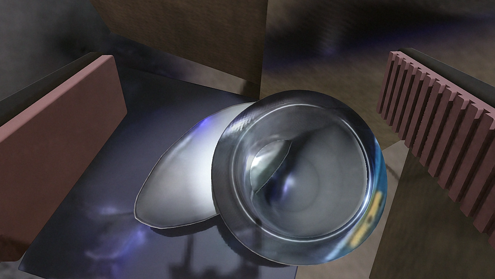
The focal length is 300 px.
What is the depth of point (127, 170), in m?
0.660
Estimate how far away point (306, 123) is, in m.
0.493
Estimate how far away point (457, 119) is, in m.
0.061
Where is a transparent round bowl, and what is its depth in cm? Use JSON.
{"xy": [304, 159], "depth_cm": 55.6}
